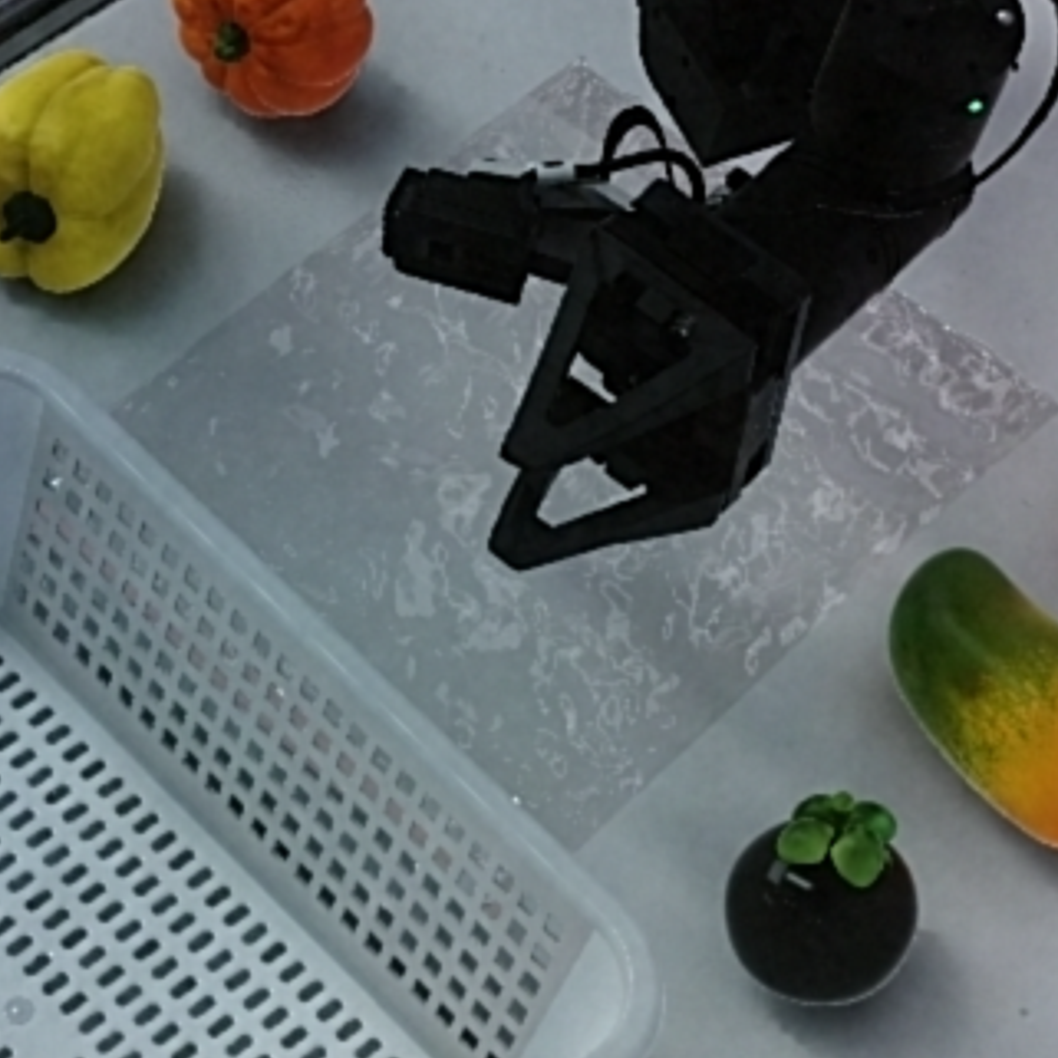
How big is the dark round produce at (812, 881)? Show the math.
Real size ≈ 6.5 cm
Endpoints: (791, 814), (850, 1001)
Apparent size = sqrt((850 - 791)^2 + (1001 - 814)^2) = 196 px
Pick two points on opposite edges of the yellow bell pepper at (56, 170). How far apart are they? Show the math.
Real size ≈ 9.1 cm
Endpoints: (24, 276), (93, 53)
Apparent size = sqrt((93 - 24)^2 + (276 - 53)^2) = 233 px
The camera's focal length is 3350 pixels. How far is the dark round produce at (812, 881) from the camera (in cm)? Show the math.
Distance from the camera = focal length * real size / apparent size = 3350 * 6.5 / 196 = 111.1 cm
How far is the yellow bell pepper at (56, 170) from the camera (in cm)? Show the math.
Distance from the camera = focal length * real size / apparent size = 3350 * 9.1 / 233 = 130.8 cm
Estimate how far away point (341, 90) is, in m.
1.32
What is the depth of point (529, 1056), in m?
1.07
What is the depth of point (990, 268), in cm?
132.6
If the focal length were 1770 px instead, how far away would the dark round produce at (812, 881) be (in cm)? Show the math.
Distance from the camera = focal length * real size / apparent size = 1770 * 6.5 / 196 = 58.7 cm
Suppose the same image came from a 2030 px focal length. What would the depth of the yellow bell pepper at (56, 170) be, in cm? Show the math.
Distance from the camera = focal length * real size / apparent size = 2030 * 9.1 / 233 = 79.3 cm
